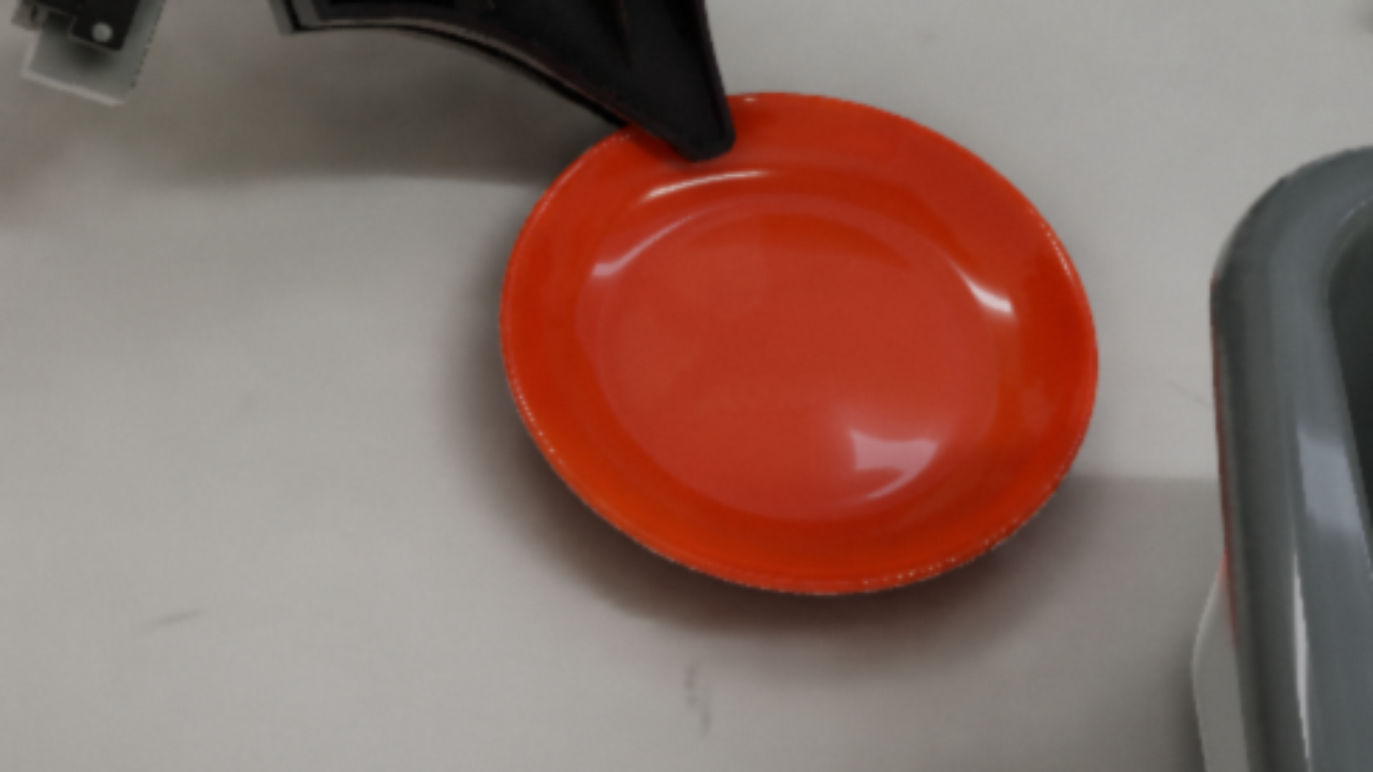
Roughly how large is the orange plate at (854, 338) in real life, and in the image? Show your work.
True span ≈ 15.3 cm
Opposite edges: (499, 343), (1097, 343)
Span in pixels = 1097 - 499 = 598 px
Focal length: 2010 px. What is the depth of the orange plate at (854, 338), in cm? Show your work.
Distance = focal length · true span / span in pixels = 2010 · 15.3 / 598 = 51.4 cm
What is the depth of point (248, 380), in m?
0.505
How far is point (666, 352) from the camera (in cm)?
51.7
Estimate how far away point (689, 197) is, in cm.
54.7
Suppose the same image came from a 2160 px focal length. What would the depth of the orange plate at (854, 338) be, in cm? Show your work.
Distance = focal length · true span / span in pixels = 2160 · 15.3 / 598 = 55.3 cm
